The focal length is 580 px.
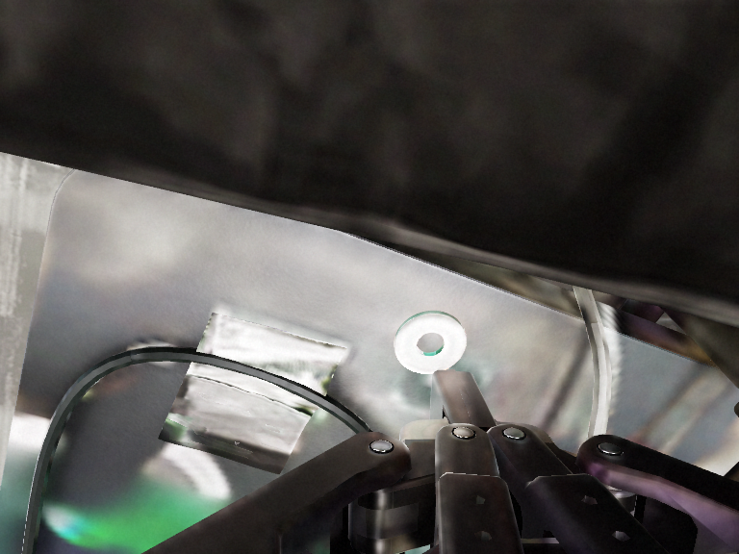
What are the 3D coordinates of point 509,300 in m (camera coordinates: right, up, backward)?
(0.039, -0.007, -0.162)

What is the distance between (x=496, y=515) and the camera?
0.090 m

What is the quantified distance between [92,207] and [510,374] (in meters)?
0.124

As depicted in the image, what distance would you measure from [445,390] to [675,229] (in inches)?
3.66

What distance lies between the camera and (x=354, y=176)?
0.206ft

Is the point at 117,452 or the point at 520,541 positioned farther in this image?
the point at 117,452

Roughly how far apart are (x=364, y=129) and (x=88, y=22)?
28mm

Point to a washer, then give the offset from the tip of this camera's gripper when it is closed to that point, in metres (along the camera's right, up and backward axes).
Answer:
[423, 362], offset (-0.008, 0.012, 0.003)

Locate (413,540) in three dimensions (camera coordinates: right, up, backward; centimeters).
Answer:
(0.9, -5.4, -11.8)

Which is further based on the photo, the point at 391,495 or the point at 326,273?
the point at 326,273

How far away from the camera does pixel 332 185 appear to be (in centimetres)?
6.3

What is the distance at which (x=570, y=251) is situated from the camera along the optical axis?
6.9 centimetres

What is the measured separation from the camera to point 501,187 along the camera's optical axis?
2.54 inches

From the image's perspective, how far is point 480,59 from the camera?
0.058m

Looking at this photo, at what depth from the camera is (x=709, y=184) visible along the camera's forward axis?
65 millimetres

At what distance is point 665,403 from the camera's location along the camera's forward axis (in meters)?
0.183

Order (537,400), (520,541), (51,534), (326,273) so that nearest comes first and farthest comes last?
(520,541) < (326,273) < (537,400) < (51,534)

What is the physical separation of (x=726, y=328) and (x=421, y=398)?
9.8cm
